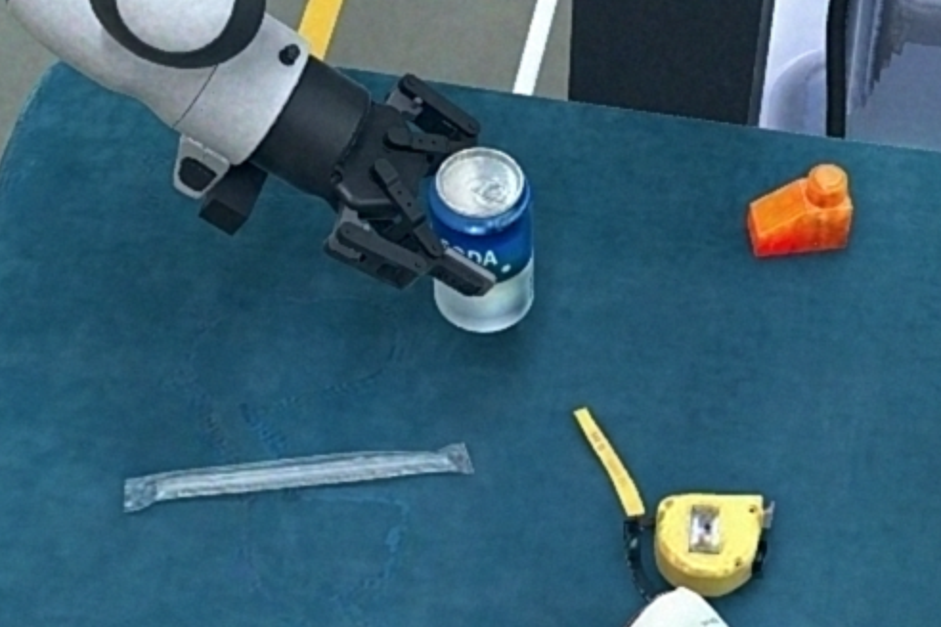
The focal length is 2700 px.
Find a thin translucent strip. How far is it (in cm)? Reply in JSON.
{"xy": [249, 473], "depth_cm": 170.6}
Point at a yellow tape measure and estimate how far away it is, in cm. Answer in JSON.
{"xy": [695, 553], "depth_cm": 164.1}
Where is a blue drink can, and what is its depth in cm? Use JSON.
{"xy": [477, 195], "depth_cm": 163.5}
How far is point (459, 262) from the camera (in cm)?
164.3
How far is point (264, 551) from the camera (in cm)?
168.6
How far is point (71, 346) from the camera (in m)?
1.784
